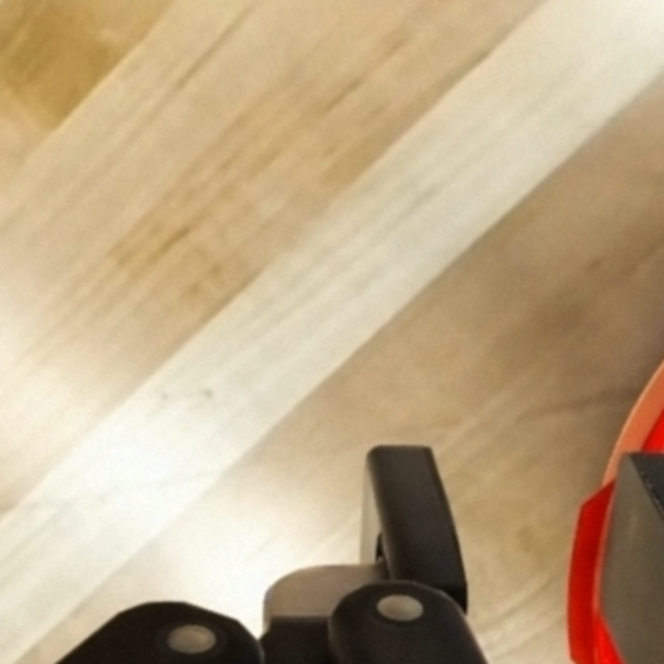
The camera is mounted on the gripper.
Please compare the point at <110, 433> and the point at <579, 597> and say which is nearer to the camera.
the point at <579, 597>

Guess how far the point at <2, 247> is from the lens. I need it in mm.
306 millimetres

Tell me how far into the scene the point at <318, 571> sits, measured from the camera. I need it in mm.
138 millimetres

